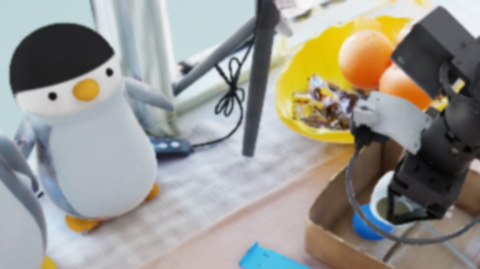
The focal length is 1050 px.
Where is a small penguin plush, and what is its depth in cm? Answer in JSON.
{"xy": [86, 148], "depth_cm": 114.9}
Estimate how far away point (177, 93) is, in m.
1.353
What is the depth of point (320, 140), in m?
1.288
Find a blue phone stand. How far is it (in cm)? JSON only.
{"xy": [253, 261], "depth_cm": 120.9}
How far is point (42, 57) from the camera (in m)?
1.098
